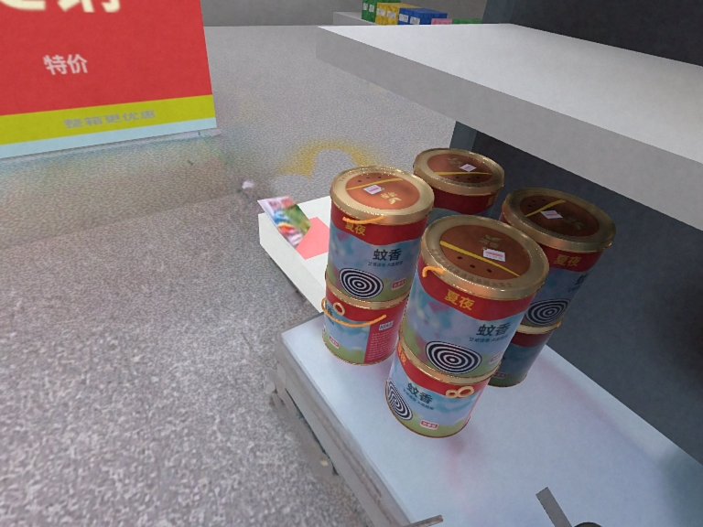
[request] So which is further, the surface at (504, 274) or the colourful packet at pixel (279, 209)? Use a full sentence.
[reply] Of the surface at (504, 274) and the colourful packet at pixel (279, 209), the one sitting further away is the colourful packet at pixel (279, 209).
[request] Which is nearer in depth, the surface at (272, 221) or the surface at (498, 304)? Use a full sentence.
[reply] Between the surface at (272, 221) and the surface at (498, 304), the one that comes first in depth is the surface at (498, 304).
[request] Work out how far the surface at (445, 376) is from the camera's viewpoint. Use a full sentence.
[reply] The image puts the surface at (445, 376) at a depth of 0.460 meters.
[request] Order the surface at (422, 416) and the surface at (506, 231) by distance to the camera: which is closest? Use a full sentence.
[reply] In this photo, of the surface at (422, 416) and the surface at (506, 231), the one closer to the camera is the surface at (506, 231).
